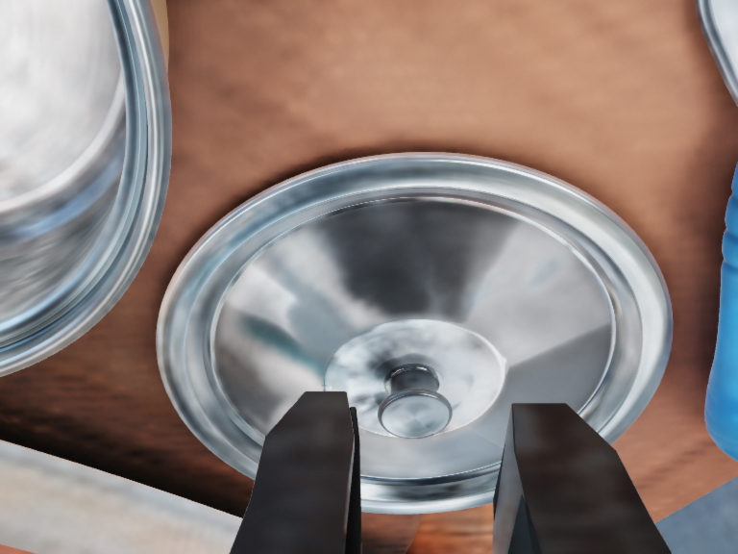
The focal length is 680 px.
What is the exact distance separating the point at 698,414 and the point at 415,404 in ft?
0.225

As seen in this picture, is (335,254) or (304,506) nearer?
(304,506)

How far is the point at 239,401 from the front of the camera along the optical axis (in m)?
0.144

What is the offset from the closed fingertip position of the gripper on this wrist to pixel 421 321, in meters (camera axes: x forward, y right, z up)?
(0.023, 0.001, 0.017)

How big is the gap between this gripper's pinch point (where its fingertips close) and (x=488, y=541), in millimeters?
99

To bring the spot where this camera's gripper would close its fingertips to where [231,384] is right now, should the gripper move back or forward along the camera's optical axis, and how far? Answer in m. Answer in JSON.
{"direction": "forward", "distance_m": 0.041}

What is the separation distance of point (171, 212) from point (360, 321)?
3.8 centimetres

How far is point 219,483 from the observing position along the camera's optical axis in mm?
166

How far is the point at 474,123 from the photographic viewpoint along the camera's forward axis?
0.343 ft

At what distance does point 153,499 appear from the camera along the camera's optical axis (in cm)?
14.3

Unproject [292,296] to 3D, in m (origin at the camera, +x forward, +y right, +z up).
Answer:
(0.123, -0.014, -0.004)

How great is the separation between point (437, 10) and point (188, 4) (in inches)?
1.34

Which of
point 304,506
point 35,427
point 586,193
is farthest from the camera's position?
point 35,427

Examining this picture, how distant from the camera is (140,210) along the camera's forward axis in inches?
3.09

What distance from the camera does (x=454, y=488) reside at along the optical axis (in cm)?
16.2

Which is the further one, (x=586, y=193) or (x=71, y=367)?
(x=71, y=367)

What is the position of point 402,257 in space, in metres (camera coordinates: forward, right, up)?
(0.117, 0.006, 0.003)

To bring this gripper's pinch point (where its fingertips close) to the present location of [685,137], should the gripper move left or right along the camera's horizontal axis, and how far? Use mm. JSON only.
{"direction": "right", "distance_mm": 41}

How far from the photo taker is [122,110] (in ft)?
0.332

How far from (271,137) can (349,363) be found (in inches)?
1.83

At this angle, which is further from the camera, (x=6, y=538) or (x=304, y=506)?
(x=6, y=538)

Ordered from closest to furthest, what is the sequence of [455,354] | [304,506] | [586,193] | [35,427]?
[304,506], [586,193], [455,354], [35,427]

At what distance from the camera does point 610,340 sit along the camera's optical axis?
5.25 inches

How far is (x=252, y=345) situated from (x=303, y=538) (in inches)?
2.41

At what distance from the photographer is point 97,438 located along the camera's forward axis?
0.507 feet

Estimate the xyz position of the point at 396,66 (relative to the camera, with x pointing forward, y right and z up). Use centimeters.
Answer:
(9.9, 0.4, 3.0)

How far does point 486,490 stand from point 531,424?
80 millimetres
